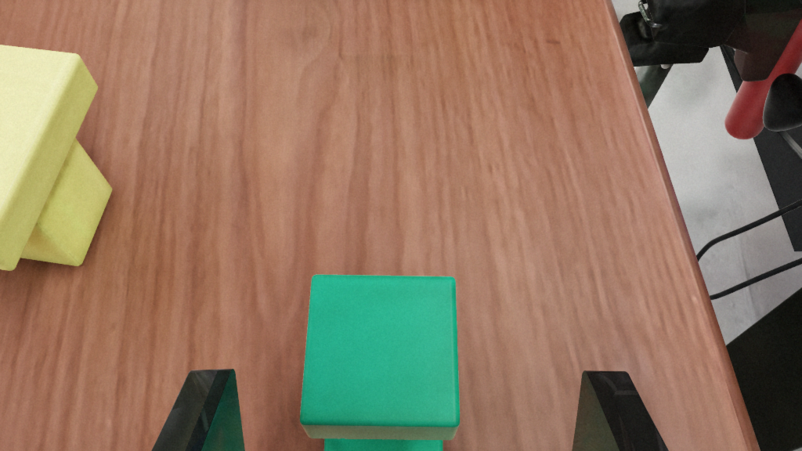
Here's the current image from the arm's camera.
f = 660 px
### From the wrist camera, does the spot at [272, 324] show up left or right of the gripper?
Left

### Looking at the gripper, is the spot at [103, 368] off to its left or its right?
Left

### I need the approach-axis distance from the fingertips to the spot at [389, 442]. No need to be exact.
Approximately 3 centimeters

### pointing line of jaws within 2 centimeters of the spot at [389, 442]
(Y/N)
N

